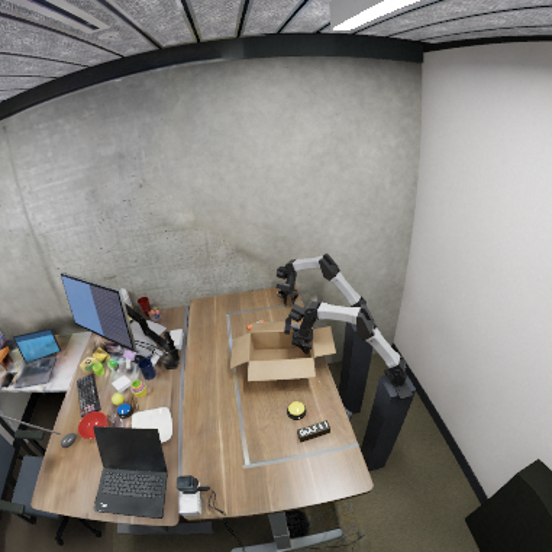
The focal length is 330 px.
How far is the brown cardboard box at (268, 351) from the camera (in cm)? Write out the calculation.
Actual size ≈ 51.5 cm
Opposite edges: (232, 351), (336, 351)
Size in the image = 336 - 232 = 104 px
Depth = focal length * actual size / size in the image = 330 * 51.5 / 104 = 163.4 cm
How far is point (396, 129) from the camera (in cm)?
181.0
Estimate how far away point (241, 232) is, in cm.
201.4
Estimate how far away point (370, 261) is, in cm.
228.0
